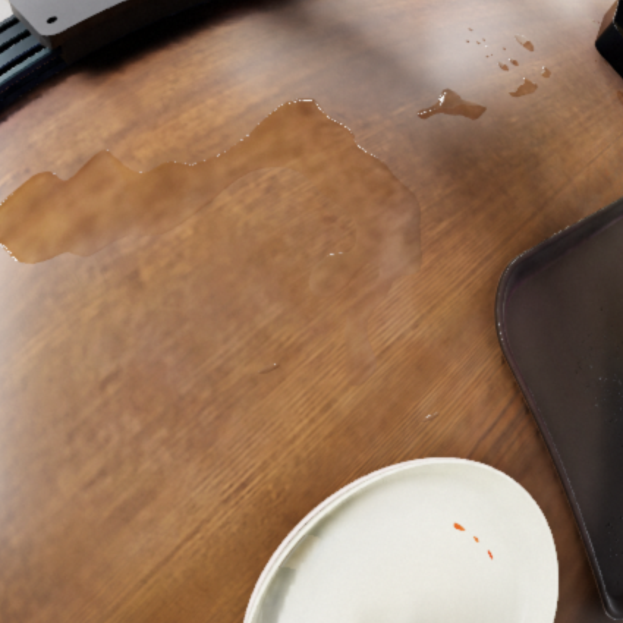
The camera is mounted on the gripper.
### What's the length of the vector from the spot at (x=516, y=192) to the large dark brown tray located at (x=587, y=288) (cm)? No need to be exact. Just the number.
8

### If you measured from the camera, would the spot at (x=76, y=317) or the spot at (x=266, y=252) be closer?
spot at (x=76, y=317)

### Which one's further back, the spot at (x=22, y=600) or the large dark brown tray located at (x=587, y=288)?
large dark brown tray located at (x=587, y=288)

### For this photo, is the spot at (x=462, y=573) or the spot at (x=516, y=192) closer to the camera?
spot at (x=462, y=573)

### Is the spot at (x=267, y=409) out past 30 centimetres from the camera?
No.

